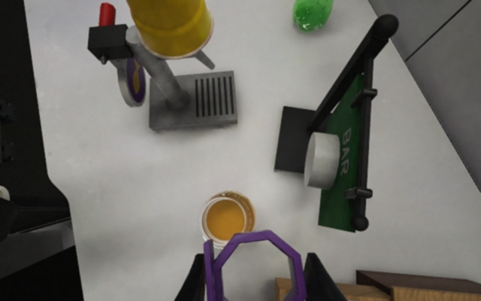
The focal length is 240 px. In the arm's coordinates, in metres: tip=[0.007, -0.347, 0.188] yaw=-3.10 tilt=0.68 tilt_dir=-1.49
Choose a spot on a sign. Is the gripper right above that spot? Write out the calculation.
Sign: pixel (351, 193)
Where the gripper would land: (251, 231)
Gap right in the image ≈ 0.067 m
Gap up in the image ≈ 0.039 m
Image right, in the arm's axes = (cos(yaw), sin(yaw)) = (cos(-3.10), sin(-3.10)) = (-0.999, -0.042)
Image up, in the arm's axes = (-sin(yaw), cos(yaw)) = (0.042, -0.999)
Move = gap right × image right + gap up × image up = 0.067 × (-0.999, -0.042) + 0.039 × (0.042, -0.999) = (-0.065, -0.042) m
Goal = tip + move = (0.007, -0.347) + (-0.065, -0.042) = (-0.058, -0.389) m
Length of the move = √((-0.065)² + (-0.042)²) = 0.077 m
Lined up (within 0.02 m)? 0.077 ≥ 0.02, so no
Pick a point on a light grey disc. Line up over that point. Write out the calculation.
Light grey disc: pixel (325, 155)
Where the gripper would land: (251, 231)
Gap right in the image ≈ 0.065 m
Gap up in the image ≈ 0.076 m
Image right, in the arm's axes = (cos(yaw), sin(yaw)) = (cos(-3.10), sin(-3.10)) = (-0.999, -0.042)
Image up, in the arm's axes = (-sin(yaw), cos(yaw)) = (0.042, -0.999)
Move = gap right × image right + gap up × image up = 0.065 × (-0.999, -0.042) + 0.076 × (0.042, -0.999) = (-0.062, -0.079) m
Goal = tip + move = (0.007, -0.347) + (-0.062, -0.079) = (-0.055, -0.426) m
Length of the move = √((-0.062)² + (-0.079)²) = 0.100 m
Lined up before the move (within 0.02 m)? 0.100 ≥ 0.02, so no
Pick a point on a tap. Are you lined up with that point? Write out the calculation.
Tap: pixel (201, 109)
Where the gripper would land: (251, 231)
Gap right in the image ≈ -0.075 m
Gap up in the image ≈ 0.180 m
Image right, in the arm's axes = (cos(yaw), sin(yaw)) = (cos(-3.10), sin(-3.10)) = (-0.999, -0.042)
Image up, in the arm's axes = (-sin(yaw), cos(yaw)) = (0.042, -0.999)
Move = gap right × image right + gap up × image up = -0.075 × (-0.999, -0.042) + 0.180 × (0.042, -0.999) = (0.082, -0.177) m
Goal = tip + move = (0.007, -0.347) + (0.082, -0.177) = (0.089, -0.524) m
Length of the move = √(0.082² + (-0.177)²) = 0.195 m
Lined up (within 0.02 m)? 0.195 ≥ 0.02, so no
